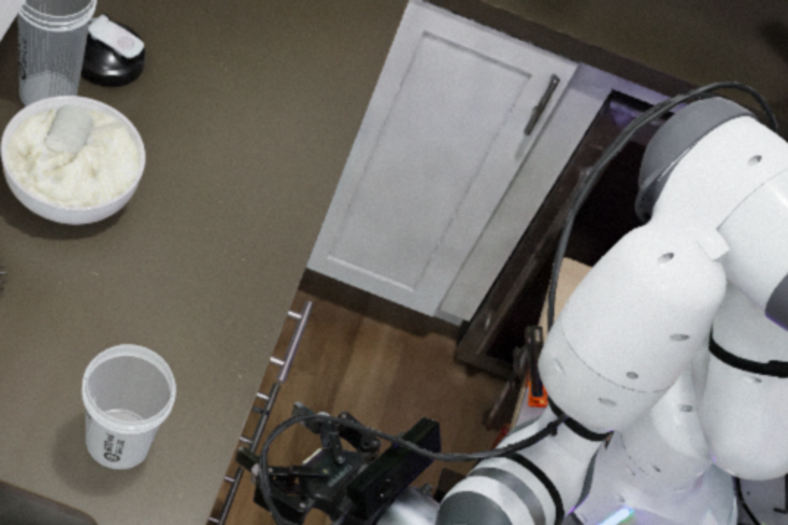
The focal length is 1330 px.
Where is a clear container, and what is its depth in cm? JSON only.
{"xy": [119, 383], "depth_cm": 141.7}
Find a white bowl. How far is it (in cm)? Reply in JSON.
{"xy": [74, 216], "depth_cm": 151.5}
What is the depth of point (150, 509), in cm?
141.5
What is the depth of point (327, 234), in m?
2.481
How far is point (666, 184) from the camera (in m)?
1.062
